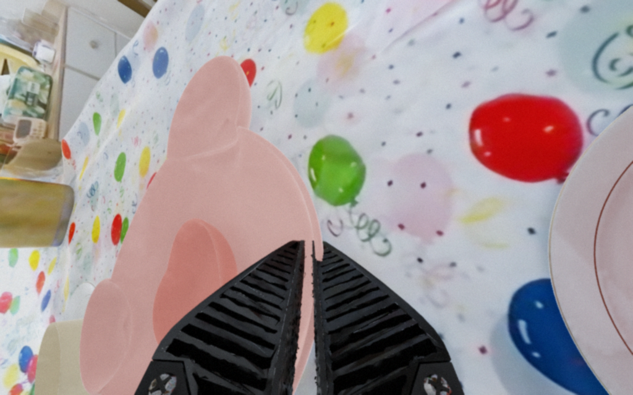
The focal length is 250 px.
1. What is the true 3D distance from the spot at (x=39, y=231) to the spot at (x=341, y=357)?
The estimated distance from the spot at (x=341, y=357) to the spot at (x=39, y=231) is 688 mm.
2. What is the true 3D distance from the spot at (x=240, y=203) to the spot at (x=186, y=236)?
The estimated distance from the spot at (x=186, y=236) to the spot at (x=240, y=203) is 40 mm.
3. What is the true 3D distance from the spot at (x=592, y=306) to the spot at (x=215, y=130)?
The estimated distance from the spot at (x=215, y=130) to the spot at (x=592, y=306) is 195 mm.
